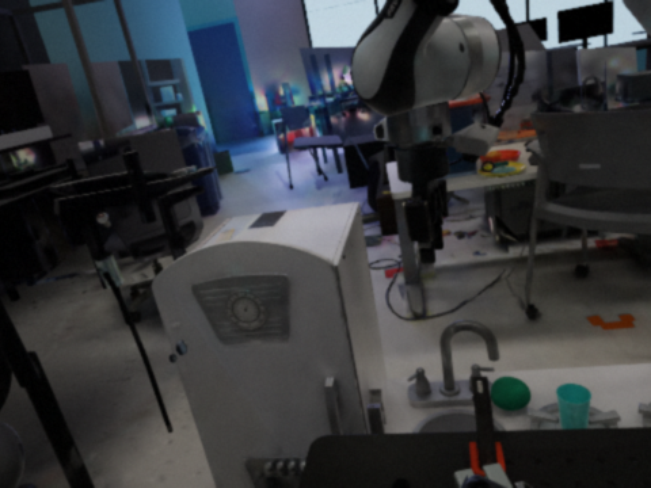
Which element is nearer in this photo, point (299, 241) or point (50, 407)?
point (50, 407)

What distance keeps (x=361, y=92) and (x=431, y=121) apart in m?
0.138

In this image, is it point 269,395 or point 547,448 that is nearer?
point 547,448

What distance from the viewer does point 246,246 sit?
62.8 centimetres

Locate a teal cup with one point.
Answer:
[574, 418]

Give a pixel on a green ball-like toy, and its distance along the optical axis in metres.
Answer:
(517,391), 0.835 metres

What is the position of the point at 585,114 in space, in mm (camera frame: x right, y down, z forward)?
(807, -403, 1525)

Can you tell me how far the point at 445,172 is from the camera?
0.693 m

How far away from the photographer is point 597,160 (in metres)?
1.587

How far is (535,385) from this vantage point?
916 millimetres

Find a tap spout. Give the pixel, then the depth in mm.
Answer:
(490, 346), 853 mm

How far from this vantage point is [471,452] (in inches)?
17.38

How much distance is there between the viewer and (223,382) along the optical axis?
71.4cm

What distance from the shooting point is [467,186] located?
74.10 inches

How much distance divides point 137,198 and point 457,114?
3.962 ft

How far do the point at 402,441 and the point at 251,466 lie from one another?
1.160 ft

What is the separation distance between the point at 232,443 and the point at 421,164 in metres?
0.501

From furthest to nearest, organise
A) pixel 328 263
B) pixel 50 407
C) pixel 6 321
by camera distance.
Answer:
pixel 328 263, pixel 50 407, pixel 6 321

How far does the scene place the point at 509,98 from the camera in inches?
26.83

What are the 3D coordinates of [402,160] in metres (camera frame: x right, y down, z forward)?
(0.108, -0.118, 0.695)
